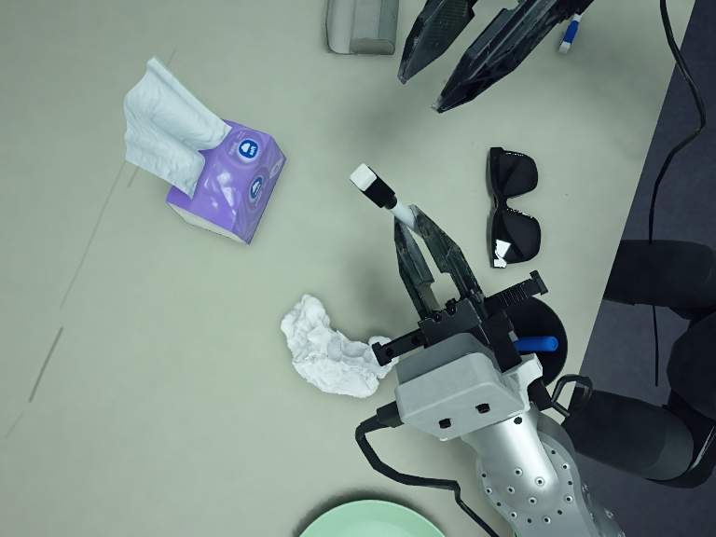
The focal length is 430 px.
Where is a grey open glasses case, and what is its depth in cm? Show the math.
Location: (378, 34)
Edges: (354, 25), (397, 28)
Size in pixels = sqrt((397 - 354)^2 + (28 - 25)^2) = 43 px
Physical size ≈ 5.3 cm
Distance = focal length * physical size / size in pixels = 430 * 5.3 / 43 = 53.0 cm
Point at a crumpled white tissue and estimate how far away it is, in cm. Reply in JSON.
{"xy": [310, 339], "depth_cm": 43.2}
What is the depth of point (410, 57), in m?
0.232
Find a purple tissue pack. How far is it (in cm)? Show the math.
Location: (183, 137)
Edges: (124, 106), (266, 205)
Size in pixels = sqrt((266 - 124)^2 + (205 - 106)^2) = 173 px
Physical size ≈ 17.7 cm
Distance = focal length * physical size / size in pixels = 430 * 17.7 / 173 = 44.0 cm
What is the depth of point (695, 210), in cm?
123.5
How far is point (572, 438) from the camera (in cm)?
59.7
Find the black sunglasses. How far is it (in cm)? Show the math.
Location: (509, 177)
Edges: (513, 152), (516, 263)
Size in pixels = sqrt((516 - 513)^2 + (263 - 152)^2) = 111 px
Physical size ≈ 13.3 cm
Distance = focal length * physical size / size in pixels = 430 * 13.3 / 111 = 51.5 cm
